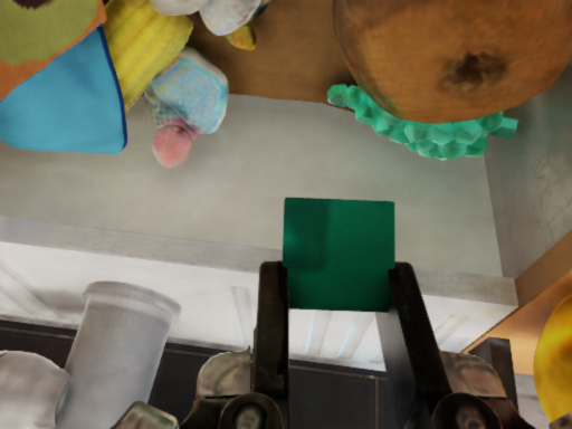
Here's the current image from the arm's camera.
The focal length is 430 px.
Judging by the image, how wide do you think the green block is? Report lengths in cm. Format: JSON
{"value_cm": 2.9}
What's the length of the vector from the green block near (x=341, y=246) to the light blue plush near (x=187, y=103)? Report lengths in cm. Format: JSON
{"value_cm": 10.3}
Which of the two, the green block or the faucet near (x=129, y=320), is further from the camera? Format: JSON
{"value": "faucet"}
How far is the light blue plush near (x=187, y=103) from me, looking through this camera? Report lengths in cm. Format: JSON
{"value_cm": 18.0}
